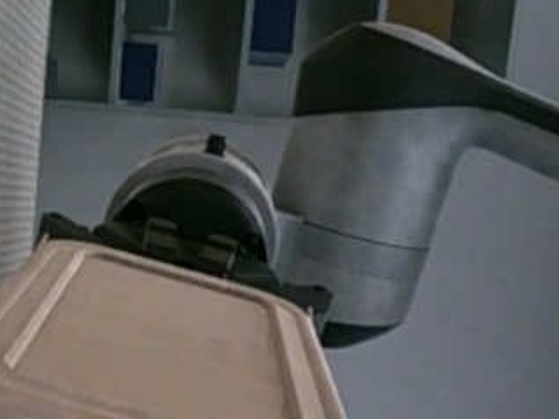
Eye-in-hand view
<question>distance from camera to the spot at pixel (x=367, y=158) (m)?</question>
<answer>0.542</answer>
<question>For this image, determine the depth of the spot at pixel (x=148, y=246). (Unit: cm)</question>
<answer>37.9</answer>
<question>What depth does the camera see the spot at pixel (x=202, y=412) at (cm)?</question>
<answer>19.0</answer>
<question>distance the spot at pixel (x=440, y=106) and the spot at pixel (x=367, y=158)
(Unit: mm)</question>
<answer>46</answer>
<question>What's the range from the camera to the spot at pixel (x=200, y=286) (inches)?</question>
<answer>11.5</answer>
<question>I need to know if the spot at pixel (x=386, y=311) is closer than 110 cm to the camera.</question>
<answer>Yes.</answer>
